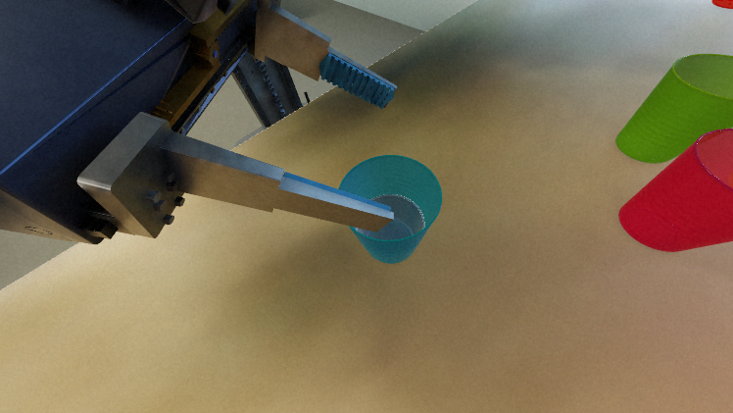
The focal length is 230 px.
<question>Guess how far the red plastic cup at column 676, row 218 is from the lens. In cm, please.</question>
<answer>16.7</answer>
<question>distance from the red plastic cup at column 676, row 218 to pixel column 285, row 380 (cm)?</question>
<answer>32.4</answer>
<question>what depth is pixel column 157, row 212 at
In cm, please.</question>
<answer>7.9</answer>
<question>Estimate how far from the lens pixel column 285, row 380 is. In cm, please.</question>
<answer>18.0</answer>
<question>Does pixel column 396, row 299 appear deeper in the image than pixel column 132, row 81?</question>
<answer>yes</answer>
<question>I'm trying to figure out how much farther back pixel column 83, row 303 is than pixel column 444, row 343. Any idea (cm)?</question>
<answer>5.2</answer>
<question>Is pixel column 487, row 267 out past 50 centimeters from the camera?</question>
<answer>no</answer>
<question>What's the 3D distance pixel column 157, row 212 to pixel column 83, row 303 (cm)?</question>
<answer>27.8</answer>
